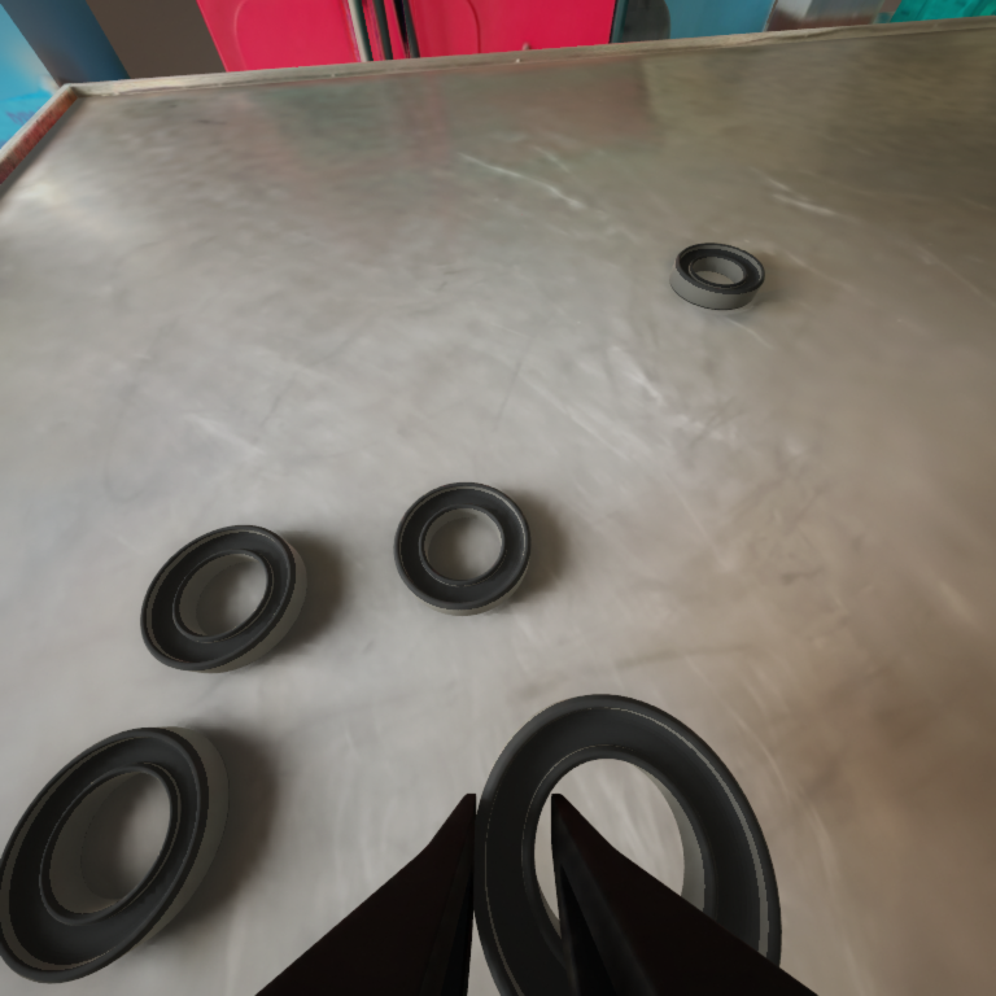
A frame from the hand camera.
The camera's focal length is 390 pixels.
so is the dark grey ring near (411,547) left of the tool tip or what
Yes.
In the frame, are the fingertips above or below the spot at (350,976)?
Above.
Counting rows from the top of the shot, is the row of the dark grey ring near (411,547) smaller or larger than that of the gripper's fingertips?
Smaller.
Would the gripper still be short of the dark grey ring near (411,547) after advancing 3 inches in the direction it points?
Yes.
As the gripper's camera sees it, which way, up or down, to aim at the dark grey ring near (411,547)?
Up.
